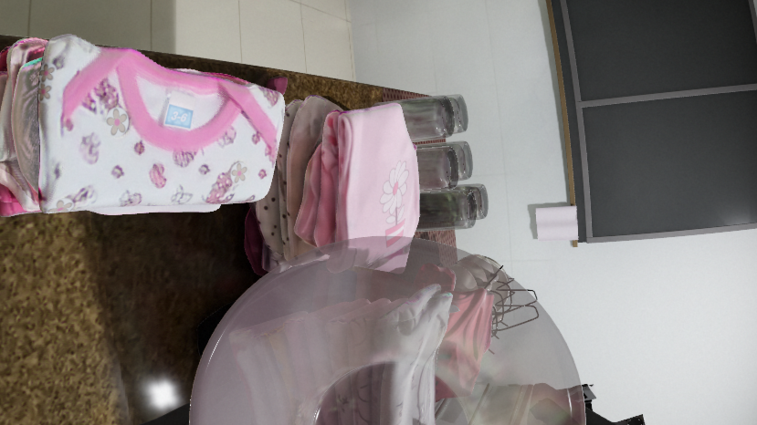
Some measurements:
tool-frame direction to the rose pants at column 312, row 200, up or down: Down.
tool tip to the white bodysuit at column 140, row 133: 228 millimeters.
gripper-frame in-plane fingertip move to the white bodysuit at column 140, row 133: 156 millimeters left; 47 millimeters up.
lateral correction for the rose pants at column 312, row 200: Left.
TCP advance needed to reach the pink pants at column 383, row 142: 340 millimeters.
